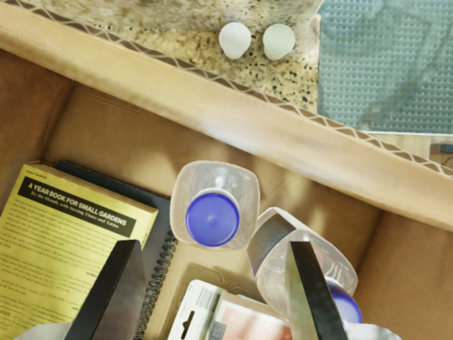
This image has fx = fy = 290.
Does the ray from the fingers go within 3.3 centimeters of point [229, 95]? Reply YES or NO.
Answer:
NO
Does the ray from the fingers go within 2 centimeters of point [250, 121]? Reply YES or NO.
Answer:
NO
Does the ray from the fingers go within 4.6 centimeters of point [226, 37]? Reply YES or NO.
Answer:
NO
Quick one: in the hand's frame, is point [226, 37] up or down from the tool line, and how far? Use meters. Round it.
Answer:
Up 0.07 meters
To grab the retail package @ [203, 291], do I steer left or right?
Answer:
Left
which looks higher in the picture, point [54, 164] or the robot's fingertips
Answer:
Point [54, 164]
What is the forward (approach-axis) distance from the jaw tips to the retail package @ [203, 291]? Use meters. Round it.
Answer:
Approx. 0.16 meters
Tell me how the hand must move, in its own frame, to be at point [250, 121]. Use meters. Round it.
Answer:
Right 0.01 meters, up 0.04 meters, forward 0.03 meters
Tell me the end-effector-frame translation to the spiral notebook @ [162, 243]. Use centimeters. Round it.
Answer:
Left 7 centimeters, down 13 centimeters, forward 19 centimeters
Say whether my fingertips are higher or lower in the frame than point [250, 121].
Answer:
Lower
